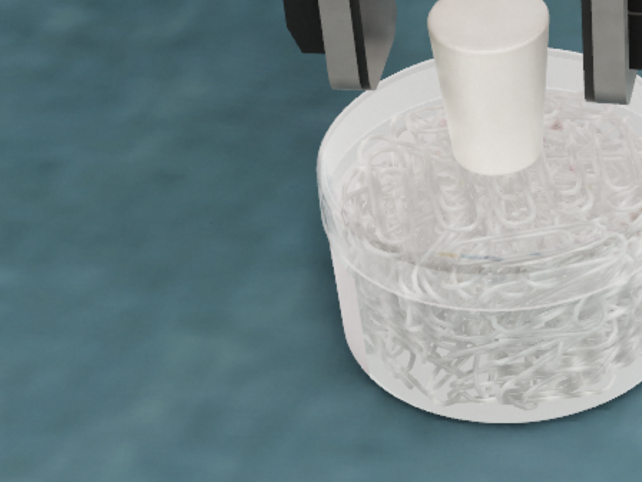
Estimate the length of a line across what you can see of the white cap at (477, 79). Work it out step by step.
Physical size ~ 1.7 cm
Edge pixels: (438, 79), (545, 79)
Apparent size = 545 - 438 = 107 px
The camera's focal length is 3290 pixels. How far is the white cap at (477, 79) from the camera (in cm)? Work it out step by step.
Distance = focal length * physical size / apparent size = 3290 * 1.7 / 107 = 52.3 cm
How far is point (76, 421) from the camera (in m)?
0.554
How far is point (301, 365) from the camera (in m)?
0.562
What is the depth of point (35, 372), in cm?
56.5
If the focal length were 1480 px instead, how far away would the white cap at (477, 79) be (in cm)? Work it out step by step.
Distance = focal length * physical size / apparent size = 1480 * 1.7 / 107 = 23.5 cm
